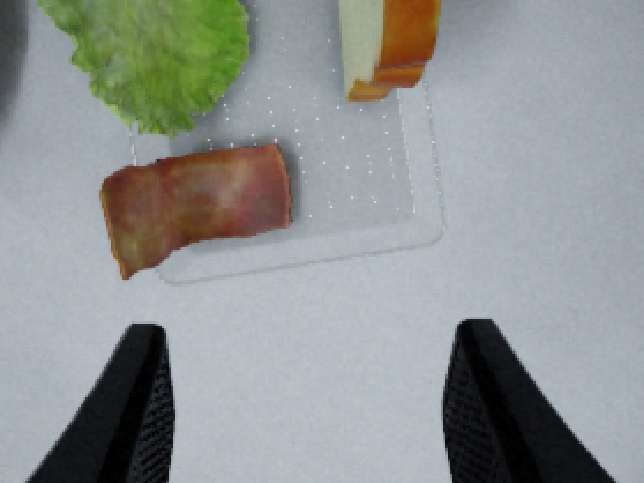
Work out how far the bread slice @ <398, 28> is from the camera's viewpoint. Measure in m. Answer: 0.264 metres.
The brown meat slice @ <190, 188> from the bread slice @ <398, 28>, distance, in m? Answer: 0.158 metres.
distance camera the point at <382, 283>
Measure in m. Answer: 0.407 metres.
